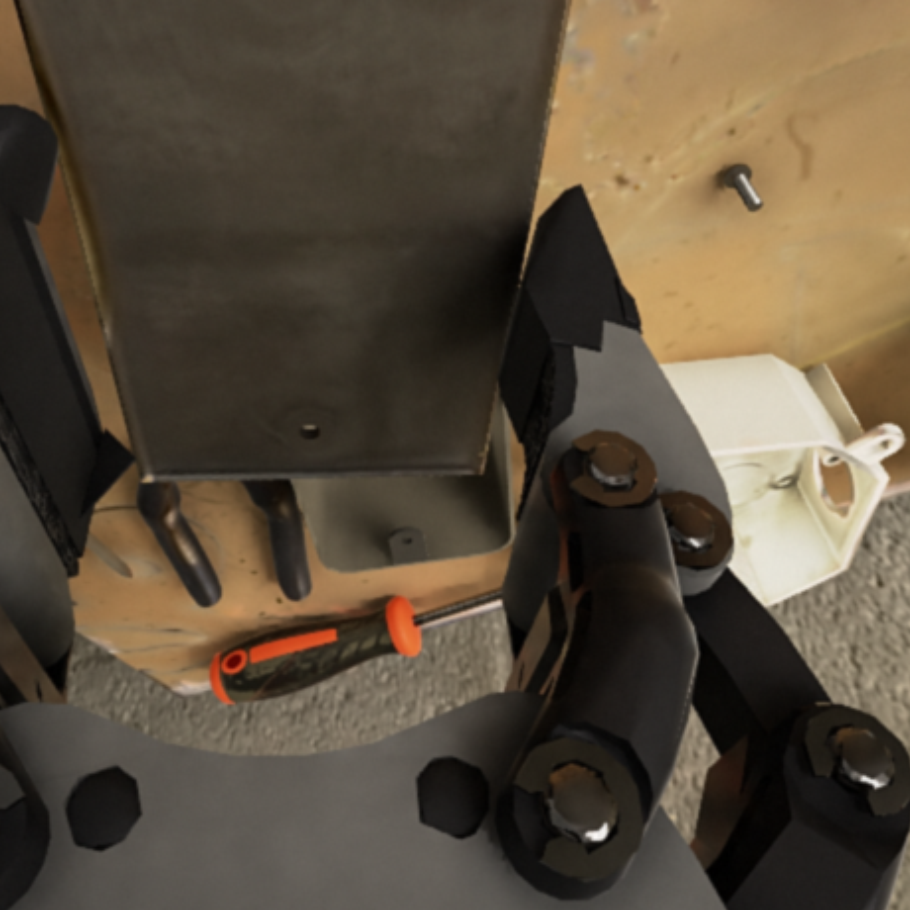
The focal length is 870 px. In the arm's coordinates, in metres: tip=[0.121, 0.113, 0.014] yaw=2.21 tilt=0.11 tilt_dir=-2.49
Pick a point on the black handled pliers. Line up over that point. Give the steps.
Black handled pliers: pixel (179, 548)
Spot straight below the gripper: (305, 12)
Offset right in the picture ≈ -0.049 m
Offset up in the picture ≈ -0.180 m
Picture right, in the arm's axes = (cos(yaw), sin(yaw)) = (cos(2.21), sin(2.21)) = (-0.597, 0.803)
Picture up, in the arm's axes = (-sin(yaw), cos(yaw)) = (-0.803, -0.597)
Move = offset right × picture right + offset up × picture up = -0.049 × (-0.597, 0.803) + (-0.180) × (-0.803, -0.597) = (0.174, 0.068) m
Goal = tip + move = (0.121, 0.113) + (0.174, 0.068) = (0.295, 0.181) m
Distance to move = √(0.174² + 0.068²) = 0.187 m
Already lined up (within 0.02 m)? 0.187 ≥ 0.02, so no
